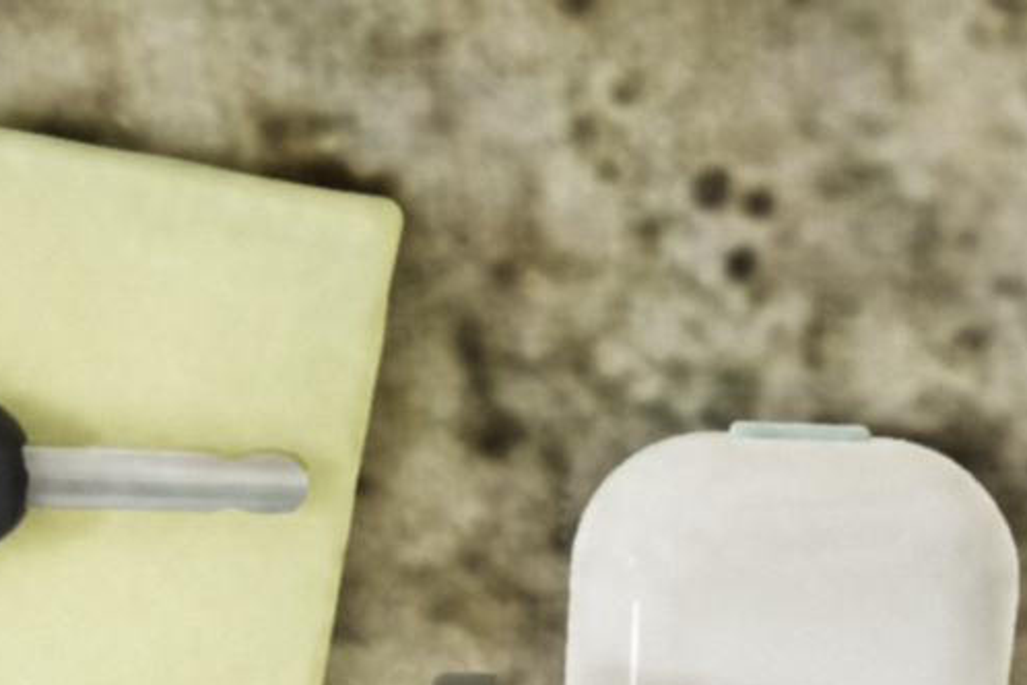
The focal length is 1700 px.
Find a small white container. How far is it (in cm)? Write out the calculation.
Position in the image: (803, 599)
Endpoints: (567, 652), (1008, 669)
Apparent size = sqrt((1008 - 567)^2 + (669 - 652)^2) = 441 px
Actual size: about 4.3 cm
Distance = focal length * actual size / apparent size = 1700 * 4.3 / 441 = 16.6 cm
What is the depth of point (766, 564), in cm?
16.2
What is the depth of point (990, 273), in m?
0.177
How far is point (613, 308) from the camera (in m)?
0.178
